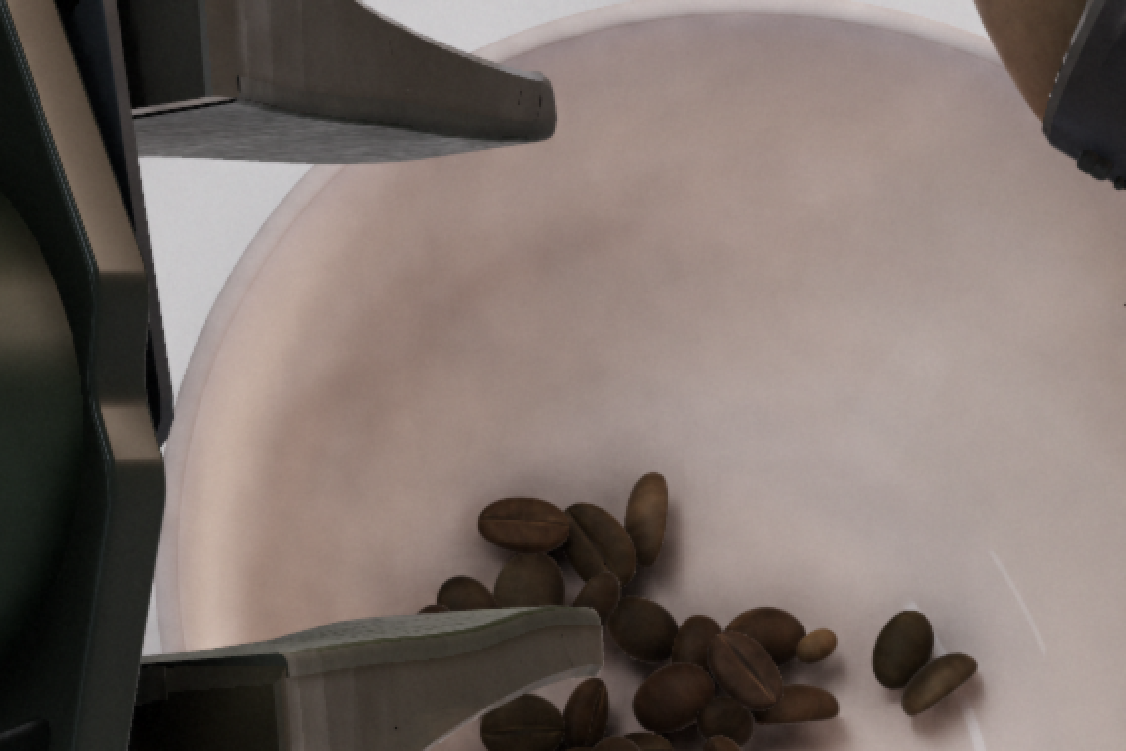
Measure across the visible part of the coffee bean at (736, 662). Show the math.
Physical size: about 1.1 cm
Edge pixels: (713, 639), (777, 703)
Apparent size = sqrt((777 - 713)^2 + (703 - 639)^2) = 91 px
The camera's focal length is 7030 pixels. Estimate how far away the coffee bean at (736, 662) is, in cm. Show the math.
Distance from the camera = focal length * physical size / apparent size = 7030 * 1.1 / 91 = 85.0 cm
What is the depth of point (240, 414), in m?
0.832
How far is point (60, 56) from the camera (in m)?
0.651
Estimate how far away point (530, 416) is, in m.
0.877
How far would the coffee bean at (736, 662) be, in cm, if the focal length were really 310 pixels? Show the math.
Distance from the camera = focal length * physical size / apparent size = 310 * 1.1 / 91 = 3.7 cm
